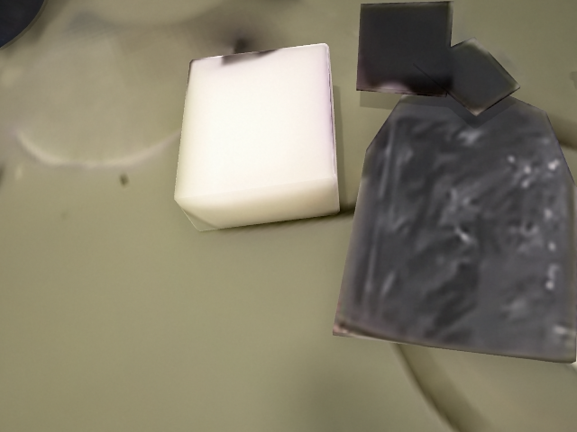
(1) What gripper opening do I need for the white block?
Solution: 4.8 cm.
